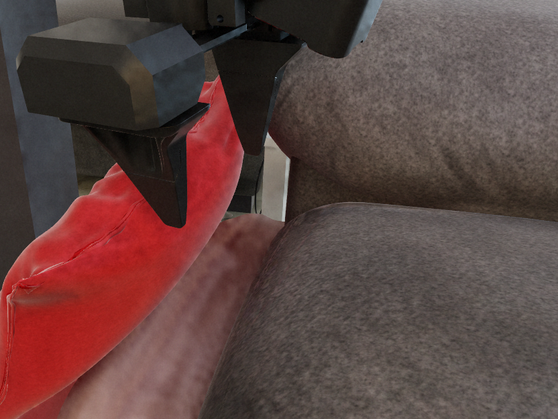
How far off is pixel (51,241) from whoever took this picture?
=> About 28.4cm.
Which is more close to camera, pixel (171,122) or pixel (60,359)?
=> Pixel (171,122).
Give me the direct distance from pixel (60,359) to pixel (175,206).
=> About 15.8cm.
Distance to pixel (425,217) exceeds distance to pixel (37,370) by how much?
=> About 5.7cm.
For this photo, is pixel (175,206) or pixel (446,221) closer to the camera?
=> Pixel (175,206).
Please compute the straight-line distance between pixel (51,241) and pixel (446,221).
=> About 26.0cm.
